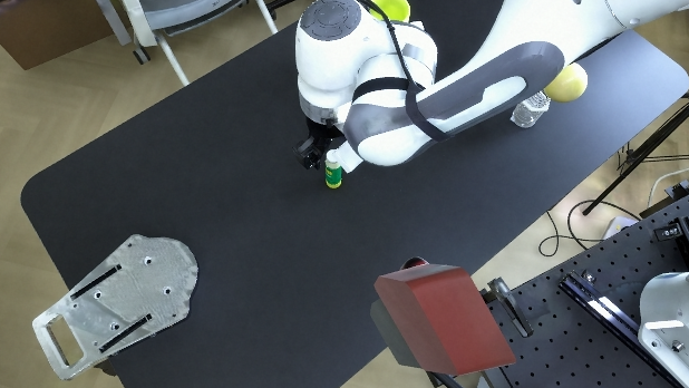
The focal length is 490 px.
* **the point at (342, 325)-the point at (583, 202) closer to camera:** The point at (342, 325)
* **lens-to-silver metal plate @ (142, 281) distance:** 865 mm
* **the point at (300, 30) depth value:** 563 mm
